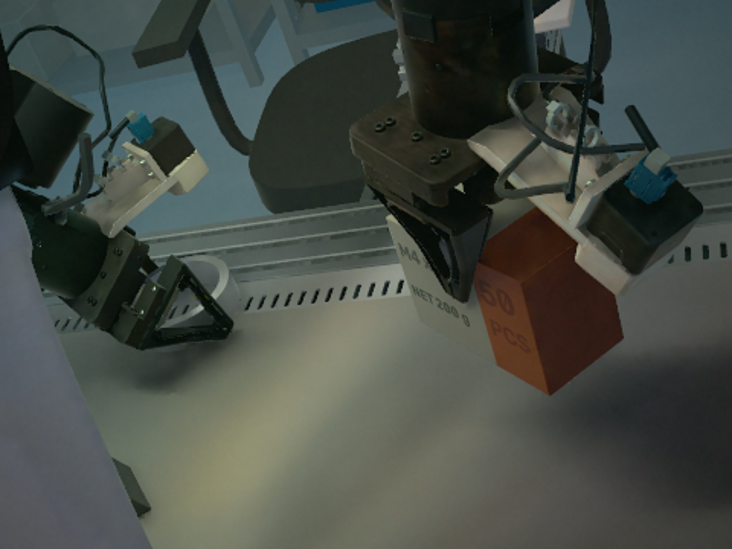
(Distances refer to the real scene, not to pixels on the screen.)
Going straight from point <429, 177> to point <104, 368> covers 44.3 centimetres.
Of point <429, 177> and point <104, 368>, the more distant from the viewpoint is point <104, 368>.
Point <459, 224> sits 49.2 centimetres from the camera.
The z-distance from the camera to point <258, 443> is 72.1 centimetres.
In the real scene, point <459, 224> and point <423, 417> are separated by 23.0 centimetres, point to point.
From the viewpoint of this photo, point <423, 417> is 69.4 centimetres away.
